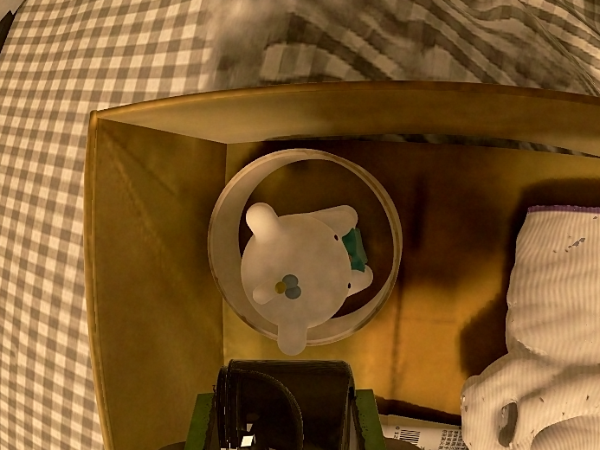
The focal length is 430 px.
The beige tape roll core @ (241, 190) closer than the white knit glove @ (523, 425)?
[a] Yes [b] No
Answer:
b
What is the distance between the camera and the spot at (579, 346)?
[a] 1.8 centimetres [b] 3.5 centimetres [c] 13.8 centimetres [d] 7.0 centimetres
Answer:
c
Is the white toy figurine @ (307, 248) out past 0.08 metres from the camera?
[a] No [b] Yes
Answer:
b
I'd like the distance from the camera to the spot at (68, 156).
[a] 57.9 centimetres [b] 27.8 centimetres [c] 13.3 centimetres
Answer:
b
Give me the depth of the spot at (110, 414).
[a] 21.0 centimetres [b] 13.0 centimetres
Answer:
b
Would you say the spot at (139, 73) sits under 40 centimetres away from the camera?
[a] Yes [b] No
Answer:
a
